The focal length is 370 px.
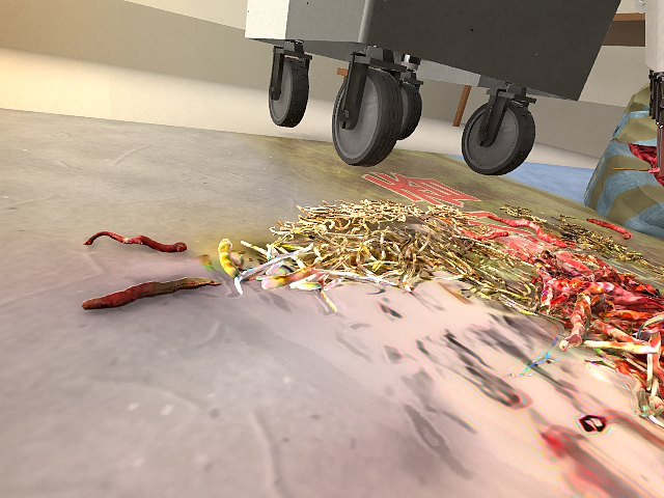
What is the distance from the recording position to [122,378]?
0.641ft

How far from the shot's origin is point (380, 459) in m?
0.181

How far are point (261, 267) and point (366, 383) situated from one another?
13.7cm

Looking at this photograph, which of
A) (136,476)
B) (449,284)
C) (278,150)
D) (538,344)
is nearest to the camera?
(136,476)

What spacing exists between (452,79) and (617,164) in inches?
19.35

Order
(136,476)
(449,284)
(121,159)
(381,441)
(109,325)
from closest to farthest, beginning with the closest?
(136,476)
(381,441)
(109,325)
(449,284)
(121,159)

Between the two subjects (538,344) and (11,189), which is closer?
(538,344)

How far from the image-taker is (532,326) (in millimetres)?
316

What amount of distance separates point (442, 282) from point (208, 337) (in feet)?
0.744

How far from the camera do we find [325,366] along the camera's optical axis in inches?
9.13

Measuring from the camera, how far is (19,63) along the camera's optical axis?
1.427 meters

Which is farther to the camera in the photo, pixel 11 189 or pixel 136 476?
pixel 11 189

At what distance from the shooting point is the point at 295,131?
1151 millimetres

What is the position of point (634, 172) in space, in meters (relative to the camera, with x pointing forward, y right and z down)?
(0.752, 0.616, -0.155)

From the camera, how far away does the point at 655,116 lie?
1.432 feet

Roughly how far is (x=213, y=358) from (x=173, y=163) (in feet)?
1.418

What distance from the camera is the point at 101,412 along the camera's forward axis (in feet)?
0.576

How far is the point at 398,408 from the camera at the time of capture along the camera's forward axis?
0.212 metres

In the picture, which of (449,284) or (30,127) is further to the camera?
(30,127)

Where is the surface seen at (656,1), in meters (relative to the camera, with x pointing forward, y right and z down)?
(0.362, 0.318, -0.243)

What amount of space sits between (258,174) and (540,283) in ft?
1.392

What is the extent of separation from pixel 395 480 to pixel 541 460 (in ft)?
0.280

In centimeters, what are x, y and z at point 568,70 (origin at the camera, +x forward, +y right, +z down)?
(71.6, 45.8, -34.7)
